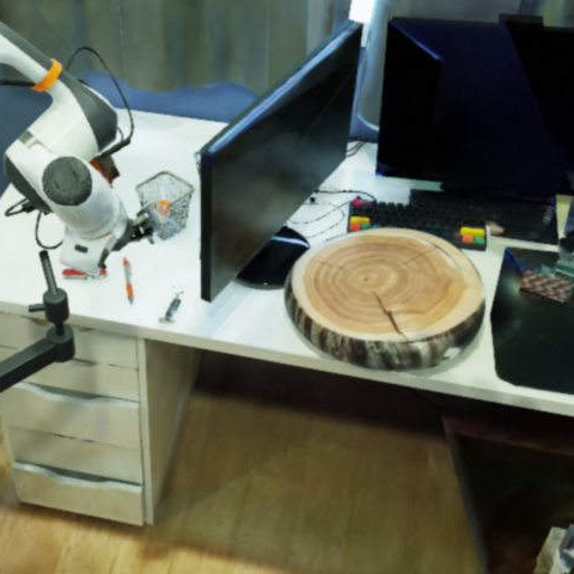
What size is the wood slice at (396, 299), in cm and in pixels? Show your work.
Physical size ≈ 38.1 cm
Edge pixels: (283, 299), (485, 299)
Size in pixels = 485 − 283 = 202 px
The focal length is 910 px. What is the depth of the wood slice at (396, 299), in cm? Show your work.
Depth = focal length × physical size ÷ size in pixels = 910 × 38.1 ÷ 202 = 171.6 cm
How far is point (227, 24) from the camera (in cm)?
208.6
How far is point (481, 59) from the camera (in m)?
1.85
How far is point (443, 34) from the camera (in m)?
1.83
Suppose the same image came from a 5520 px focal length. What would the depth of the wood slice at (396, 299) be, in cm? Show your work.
Depth = focal length × physical size ÷ size in pixels = 5520 × 38.1 ÷ 202 = 1041.1 cm
